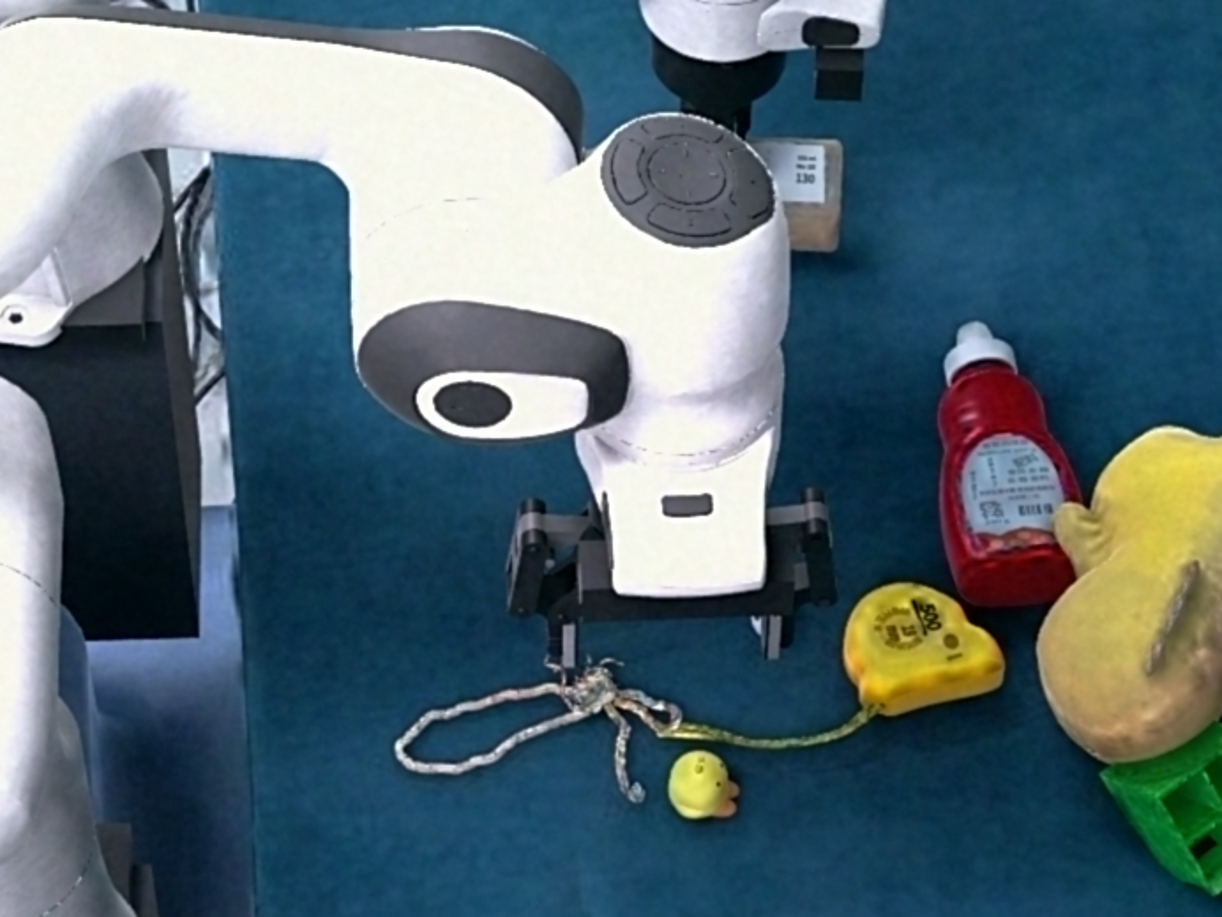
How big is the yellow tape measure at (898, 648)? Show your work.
True size ≈ 7.5 cm
Edge pixels: (844, 662), (980, 628)
Apparent size = √((980 − 844)² + (662 − 628)²) = 140 px
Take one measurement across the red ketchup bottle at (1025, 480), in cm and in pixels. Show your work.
True size ≈ 7.4 cm
Edge pixels: (939, 486), (1075, 477)
Apparent size = √((1075 − 939)² + (486 − 477)²) = 136 px
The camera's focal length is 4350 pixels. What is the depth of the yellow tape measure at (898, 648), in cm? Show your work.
Depth = focal length × true size ÷ apparent size = 4350 × 7.5 ÷ 140 = 233.0 cm
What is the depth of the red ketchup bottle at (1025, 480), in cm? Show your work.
Depth = focal length × true size ÷ apparent size = 4350 × 7.4 ÷ 136 = 236.7 cm
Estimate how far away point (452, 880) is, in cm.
228.8
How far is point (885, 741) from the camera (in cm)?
233.9
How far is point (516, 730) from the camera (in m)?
2.342
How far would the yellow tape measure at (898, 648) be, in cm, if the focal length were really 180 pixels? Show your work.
Depth = focal length × true size ÷ apparent size = 180 × 7.5 ÷ 140 = 9.6 cm
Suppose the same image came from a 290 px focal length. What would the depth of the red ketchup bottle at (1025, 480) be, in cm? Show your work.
Depth = focal length × true size ÷ apparent size = 290 × 7.4 ÷ 136 = 15.8 cm
